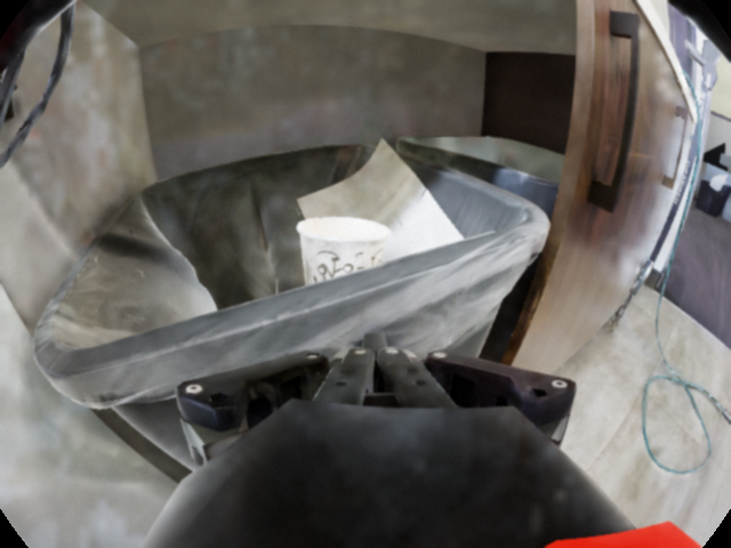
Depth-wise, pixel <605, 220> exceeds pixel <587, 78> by 5.7 in.
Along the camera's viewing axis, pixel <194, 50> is 16.9 in out.
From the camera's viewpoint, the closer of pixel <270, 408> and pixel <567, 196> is pixel <270, 408>.
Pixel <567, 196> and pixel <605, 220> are 6.1 in apart.
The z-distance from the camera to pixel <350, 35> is 21.9 in.
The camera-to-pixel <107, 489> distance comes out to 4.9 in.
